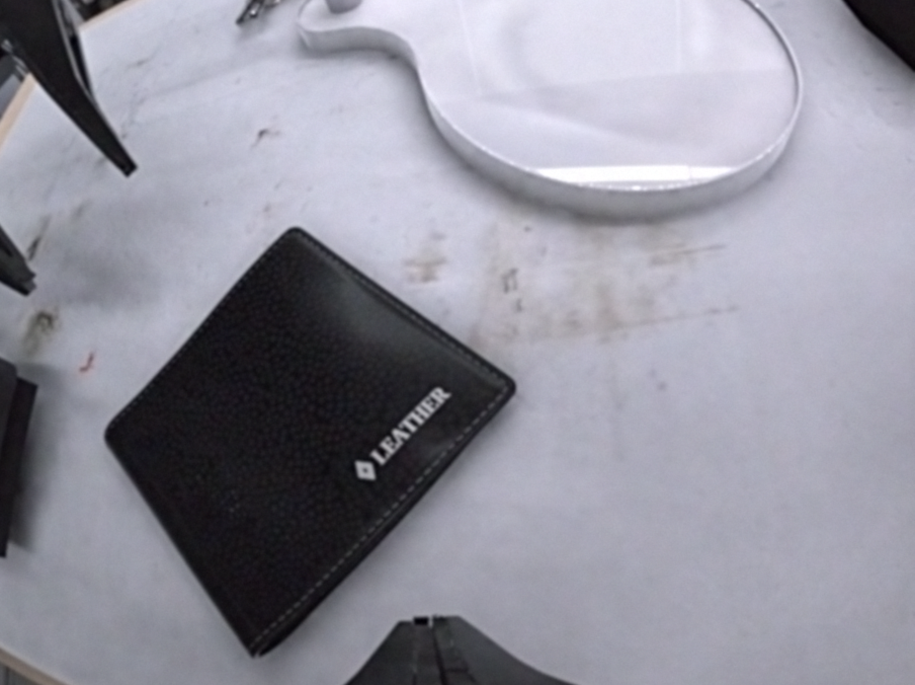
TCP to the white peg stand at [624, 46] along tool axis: 11.1 centimetres.
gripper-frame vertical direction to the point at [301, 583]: Down.
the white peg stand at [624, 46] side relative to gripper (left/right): Right.
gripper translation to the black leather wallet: Left: 4.4 centimetres, then up: 1.6 centimetres, then forward: 7.3 centimetres.
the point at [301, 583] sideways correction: Left: 3.3 centimetres.
